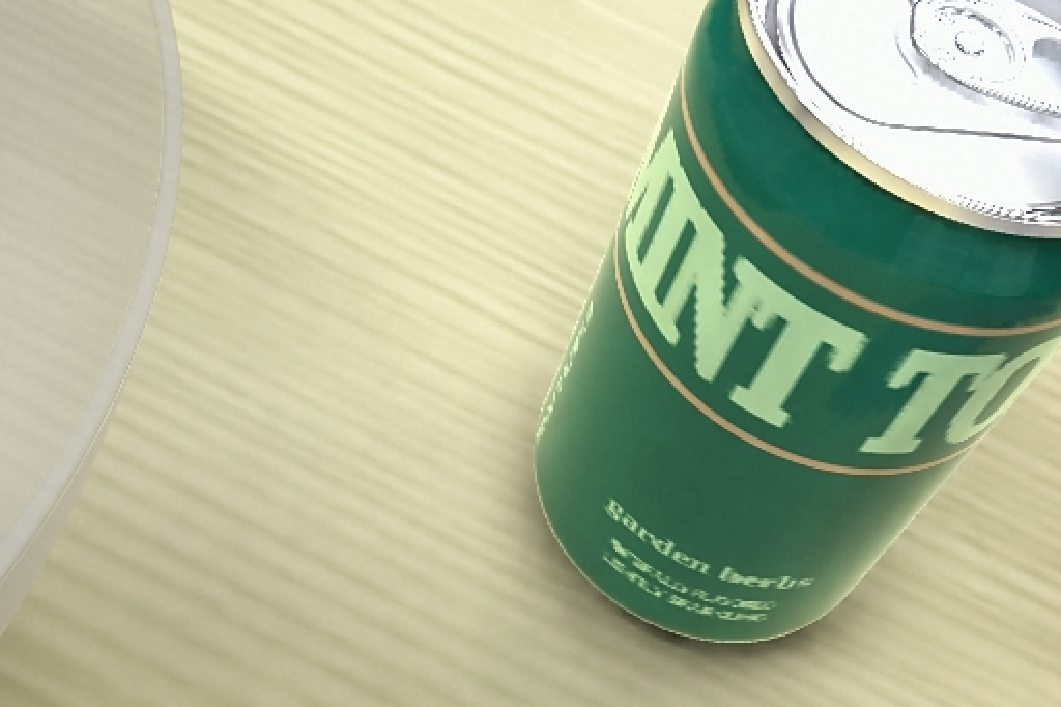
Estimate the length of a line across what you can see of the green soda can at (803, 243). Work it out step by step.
Actual size ≈ 5.3 cm
Edges: (651, 137), (1019, 393)
Size in the image = sqrt((1019 - 651)^2 + (393 - 137)^2) = 448 px
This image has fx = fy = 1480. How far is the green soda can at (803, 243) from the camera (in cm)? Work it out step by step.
Depth = focal length * actual size / size in the image = 1480 * 5.3 / 448 = 17.5 cm
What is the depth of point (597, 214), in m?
0.277
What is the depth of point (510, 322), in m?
0.257
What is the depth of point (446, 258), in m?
0.262
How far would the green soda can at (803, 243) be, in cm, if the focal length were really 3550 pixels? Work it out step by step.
Depth = focal length * actual size / size in the image = 3550 * 5.3 / 448 = 42.0 cm
